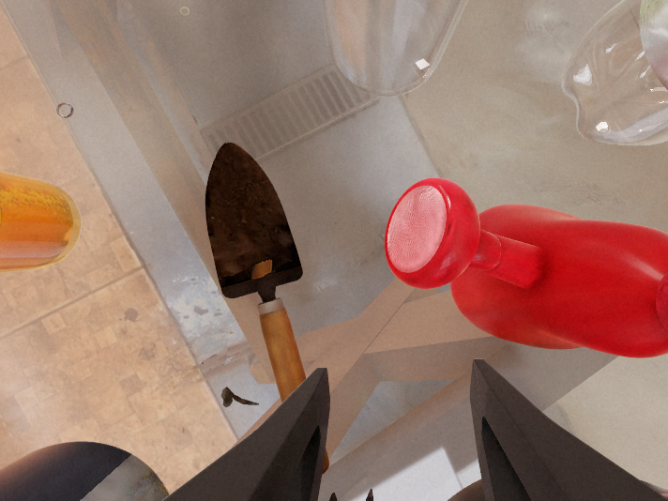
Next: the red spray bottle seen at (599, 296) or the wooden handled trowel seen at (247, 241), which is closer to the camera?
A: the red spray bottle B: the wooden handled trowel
A
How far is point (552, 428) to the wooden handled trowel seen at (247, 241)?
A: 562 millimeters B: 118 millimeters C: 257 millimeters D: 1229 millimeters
C
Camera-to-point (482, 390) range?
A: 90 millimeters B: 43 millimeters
A
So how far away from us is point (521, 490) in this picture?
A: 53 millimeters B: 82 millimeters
B
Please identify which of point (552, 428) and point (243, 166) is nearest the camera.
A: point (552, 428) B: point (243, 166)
A
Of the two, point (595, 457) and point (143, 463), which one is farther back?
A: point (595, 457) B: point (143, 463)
B
